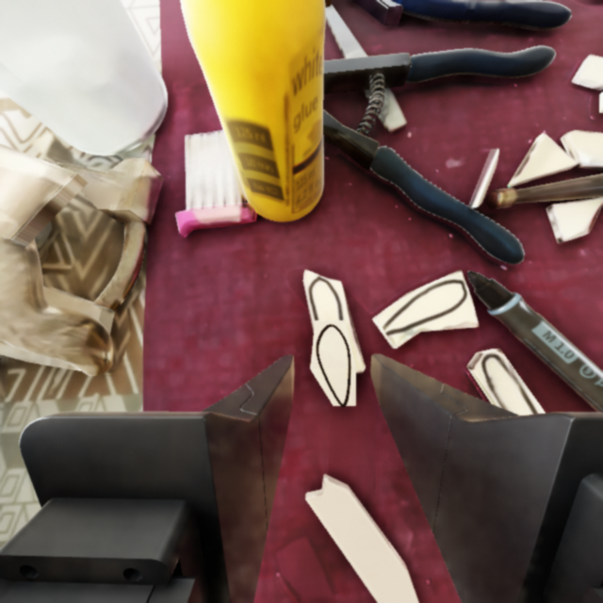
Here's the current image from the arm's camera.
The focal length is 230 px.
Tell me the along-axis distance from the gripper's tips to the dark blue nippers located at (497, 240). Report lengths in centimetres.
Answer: Approx. 3.5 cm.
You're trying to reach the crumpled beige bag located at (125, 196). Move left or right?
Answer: Left for the crumpled beige bag located at (125, 196).
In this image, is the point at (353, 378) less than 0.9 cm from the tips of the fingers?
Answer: nope
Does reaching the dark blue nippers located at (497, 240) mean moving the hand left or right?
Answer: Right, judging by the image.
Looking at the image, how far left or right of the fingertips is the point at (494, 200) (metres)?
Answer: Maybe 0.093 m to the right.
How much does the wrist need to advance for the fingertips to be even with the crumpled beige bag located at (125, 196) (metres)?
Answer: Roughly 0.036 m ahead of the tips.
